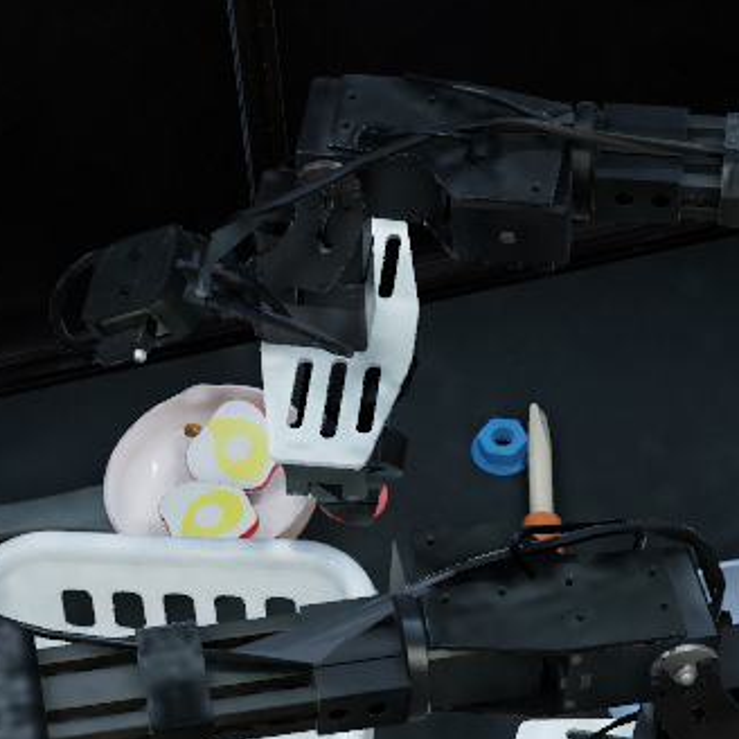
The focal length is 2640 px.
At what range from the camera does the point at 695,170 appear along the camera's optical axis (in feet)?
3.410

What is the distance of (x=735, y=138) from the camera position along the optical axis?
1033mm

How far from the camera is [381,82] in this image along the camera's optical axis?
41.85 inches

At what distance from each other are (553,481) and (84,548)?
28.2 centimetres

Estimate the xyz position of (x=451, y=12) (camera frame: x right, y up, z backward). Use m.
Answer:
(0.043, 0.187, -1.378)

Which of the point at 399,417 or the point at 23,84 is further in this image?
the point at 399,417

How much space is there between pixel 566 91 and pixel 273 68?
0.187m

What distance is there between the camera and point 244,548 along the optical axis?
4.141 feet

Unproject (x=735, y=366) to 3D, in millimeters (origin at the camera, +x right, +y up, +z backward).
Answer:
(204, 2, -1467)

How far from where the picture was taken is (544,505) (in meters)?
1.392

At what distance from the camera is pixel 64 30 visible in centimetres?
132.4

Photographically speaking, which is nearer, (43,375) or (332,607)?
(332,607)

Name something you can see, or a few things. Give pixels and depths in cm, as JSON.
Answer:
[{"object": "orange screwdriver", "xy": [535, 442], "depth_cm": 142.0}, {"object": "blue toy", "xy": [490, 449], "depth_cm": 142.2}]

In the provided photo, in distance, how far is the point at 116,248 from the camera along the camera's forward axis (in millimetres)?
1167

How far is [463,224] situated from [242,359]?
0.476 m

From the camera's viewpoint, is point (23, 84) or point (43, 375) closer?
point (23, 84)

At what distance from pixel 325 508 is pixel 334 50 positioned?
0.888 ft

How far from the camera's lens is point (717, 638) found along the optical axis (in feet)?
3.202
